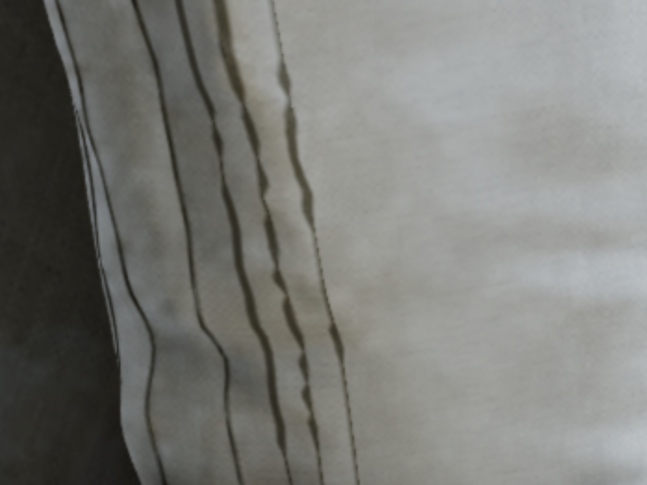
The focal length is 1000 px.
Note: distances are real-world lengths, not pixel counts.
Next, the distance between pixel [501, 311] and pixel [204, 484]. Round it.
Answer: 2 inches
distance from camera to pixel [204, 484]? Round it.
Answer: 5 inches
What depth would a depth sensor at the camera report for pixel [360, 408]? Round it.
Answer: 5 inches
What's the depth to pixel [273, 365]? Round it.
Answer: 5 inches
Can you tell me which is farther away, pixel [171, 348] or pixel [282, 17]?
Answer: pixel [171, 348]
